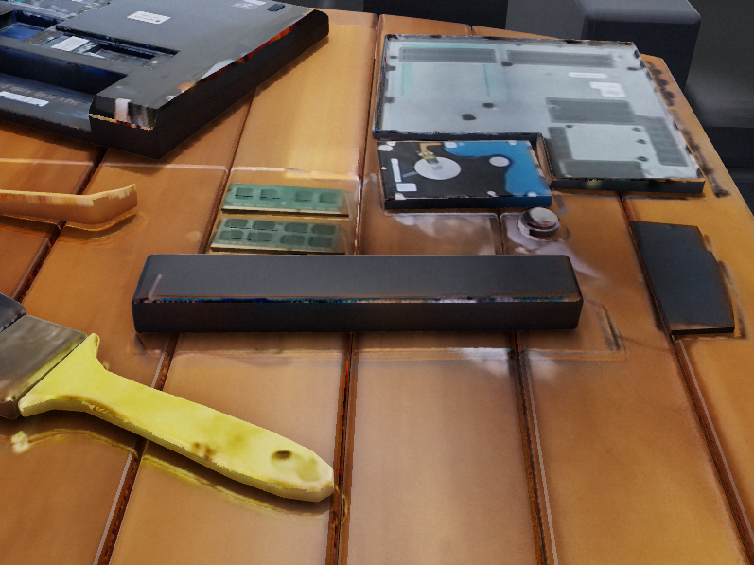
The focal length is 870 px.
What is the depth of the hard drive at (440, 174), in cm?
53.4
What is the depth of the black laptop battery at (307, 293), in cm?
40.4
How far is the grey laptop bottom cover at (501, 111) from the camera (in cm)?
60.8
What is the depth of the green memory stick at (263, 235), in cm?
46.6
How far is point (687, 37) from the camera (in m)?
1.450
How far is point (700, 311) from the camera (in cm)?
44.1
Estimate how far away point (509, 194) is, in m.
0.512
